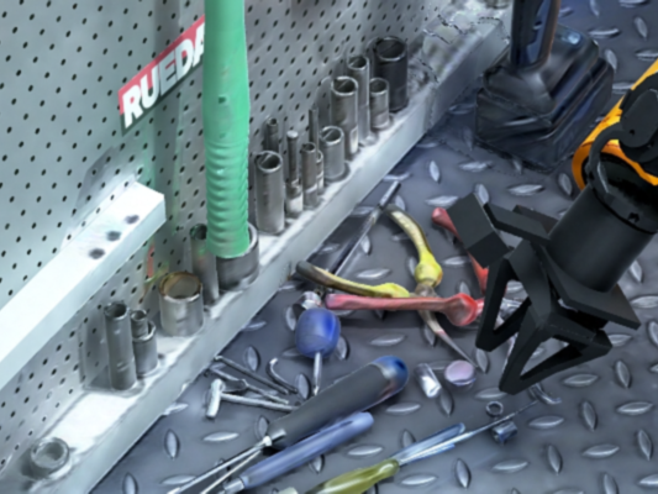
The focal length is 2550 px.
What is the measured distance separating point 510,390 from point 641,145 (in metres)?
0.207

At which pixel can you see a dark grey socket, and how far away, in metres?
(389,61), 1.979 metres

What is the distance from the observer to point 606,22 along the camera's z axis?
2.145m

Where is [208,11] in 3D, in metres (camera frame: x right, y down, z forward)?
(-0.079, -0.153, 1.662)

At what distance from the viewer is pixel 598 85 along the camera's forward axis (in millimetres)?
2027

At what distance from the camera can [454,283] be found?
6.357 ft

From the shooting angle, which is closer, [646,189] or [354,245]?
[646,189]

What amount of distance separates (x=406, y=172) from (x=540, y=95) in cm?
12.8

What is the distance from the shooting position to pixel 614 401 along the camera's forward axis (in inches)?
73.06

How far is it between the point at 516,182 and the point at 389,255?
0.130 meters

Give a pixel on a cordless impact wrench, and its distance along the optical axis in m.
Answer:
(536, 126), 1.987 m

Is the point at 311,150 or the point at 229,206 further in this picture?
the point at 311,150

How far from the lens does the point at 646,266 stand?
6.403 feet

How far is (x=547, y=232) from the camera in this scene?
1.748m

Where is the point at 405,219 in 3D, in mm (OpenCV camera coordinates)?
(59, -21, 1958)

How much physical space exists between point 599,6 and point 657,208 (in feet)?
1.574

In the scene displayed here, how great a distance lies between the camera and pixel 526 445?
1.828 m

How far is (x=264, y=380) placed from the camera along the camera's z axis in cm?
186.7

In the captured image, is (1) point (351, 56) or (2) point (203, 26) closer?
(2) point (203, 26)

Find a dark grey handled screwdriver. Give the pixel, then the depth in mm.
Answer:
(373,384), 1836 mm

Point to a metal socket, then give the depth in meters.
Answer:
(296, 208), 1.931 meters
